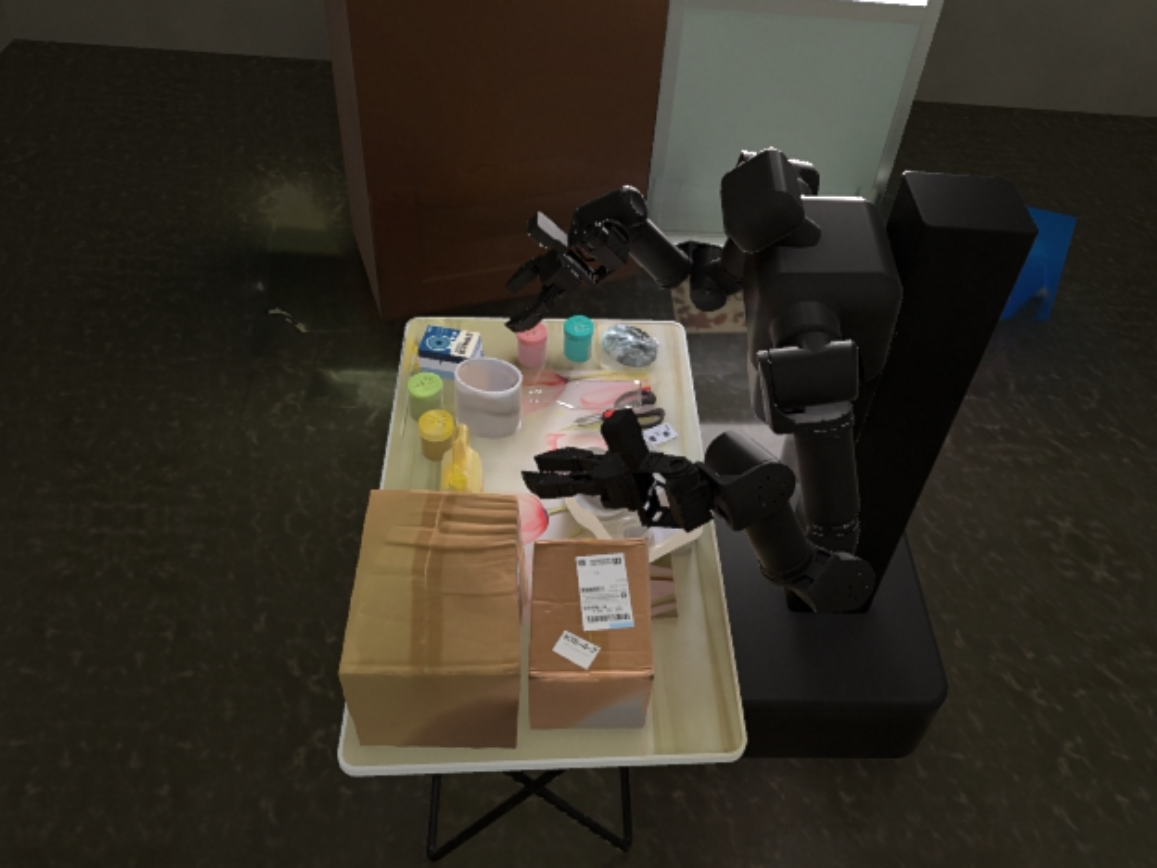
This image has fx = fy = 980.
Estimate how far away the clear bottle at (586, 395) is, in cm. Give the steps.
True size ≈ 22.5 cm
Edge pixels: (528, 395), (641, 395)
Size in the image = 641 − 528 = 113 px
Distance from the camera = focal length × true size ÷ size in the image = 980 × 22.5 ÷ 113 = 195.1 cm
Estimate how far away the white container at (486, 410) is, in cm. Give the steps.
True size ≈ 15.0 cm
Edge pixels: (488, 358), (488, 437)
Size in the image = 437 − 358 = 79 px
Distance from the camera = focal length × true size ÷ size in the image = 980 × 15.0 ÷ 79 = 186.1 cm
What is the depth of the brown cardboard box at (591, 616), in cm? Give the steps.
True size ≈ 27.4 cm
Edge pixels: (591, 540), (591, 728)
Size in the image = 728 − 540 = 188 px
Distance from the camera = focal length × true size ÷ size in the image = 980 × 27.4 ÷ 188 = 142.8 cm
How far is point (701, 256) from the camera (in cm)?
196.3
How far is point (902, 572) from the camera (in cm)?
221.5
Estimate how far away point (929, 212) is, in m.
1.459
